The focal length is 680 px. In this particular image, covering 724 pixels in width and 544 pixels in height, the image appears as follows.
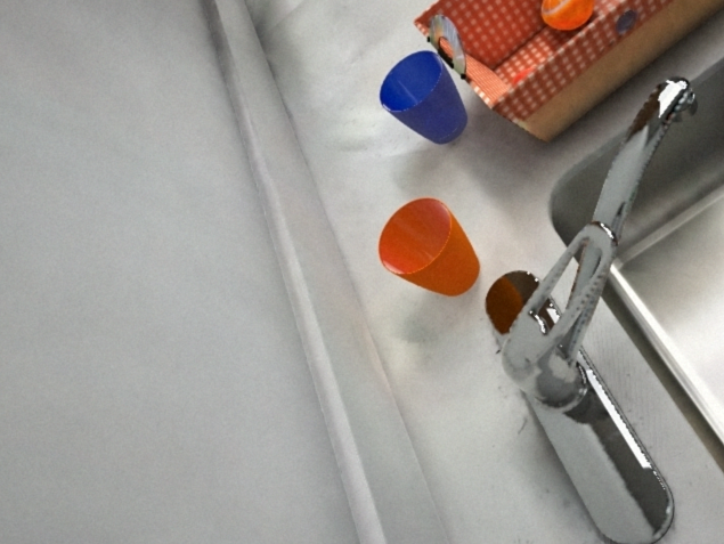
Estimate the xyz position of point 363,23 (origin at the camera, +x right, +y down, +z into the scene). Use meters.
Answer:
(0.004, -0.345, 0.953)

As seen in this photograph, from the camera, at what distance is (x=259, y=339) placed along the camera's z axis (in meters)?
0.55

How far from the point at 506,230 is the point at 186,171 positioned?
0.30 metres

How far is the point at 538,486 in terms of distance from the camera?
0.52m

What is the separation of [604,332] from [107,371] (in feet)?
1.21

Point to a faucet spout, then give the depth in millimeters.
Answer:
(648, 124), 429 millimeters

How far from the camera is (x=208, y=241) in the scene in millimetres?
582

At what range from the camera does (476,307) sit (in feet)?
2.06

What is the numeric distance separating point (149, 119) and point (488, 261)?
338 mm

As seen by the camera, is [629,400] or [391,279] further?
[391,279]

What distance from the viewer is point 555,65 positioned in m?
0.58

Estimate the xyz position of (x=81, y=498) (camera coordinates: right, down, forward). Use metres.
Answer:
(-0.127, 0.104, 0.323)

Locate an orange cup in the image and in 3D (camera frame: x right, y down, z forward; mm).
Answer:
(429, 254), at (67, -17, 665)

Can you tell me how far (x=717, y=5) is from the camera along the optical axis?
1.972ft

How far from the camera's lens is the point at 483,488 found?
546mm

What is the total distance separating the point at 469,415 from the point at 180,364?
0.845 ft

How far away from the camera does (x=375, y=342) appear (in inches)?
26.93

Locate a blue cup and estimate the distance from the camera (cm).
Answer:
[430, 105], 68.5 cm

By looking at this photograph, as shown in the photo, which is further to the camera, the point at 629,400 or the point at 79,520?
the point at 629,400

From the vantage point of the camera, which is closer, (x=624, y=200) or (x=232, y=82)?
(x=624, y=200)
